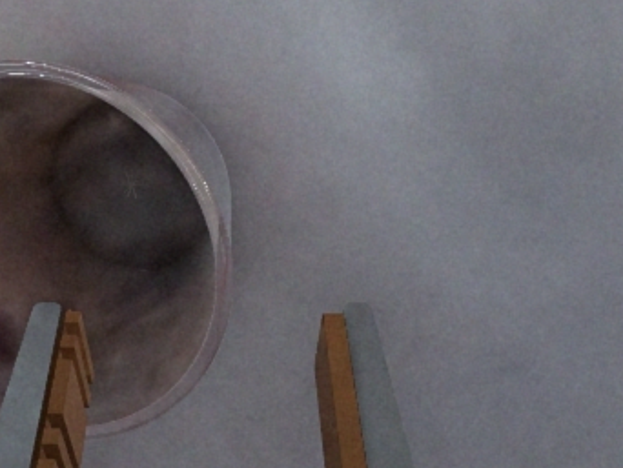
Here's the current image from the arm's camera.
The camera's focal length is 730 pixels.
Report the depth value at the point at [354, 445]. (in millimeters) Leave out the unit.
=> 93
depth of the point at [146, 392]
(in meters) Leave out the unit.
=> 0.136
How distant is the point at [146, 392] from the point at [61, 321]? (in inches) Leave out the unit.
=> 1.5
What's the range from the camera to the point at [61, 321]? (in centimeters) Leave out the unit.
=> 10.1
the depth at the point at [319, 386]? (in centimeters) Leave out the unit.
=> 11.0
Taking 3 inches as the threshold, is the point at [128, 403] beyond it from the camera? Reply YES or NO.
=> YES
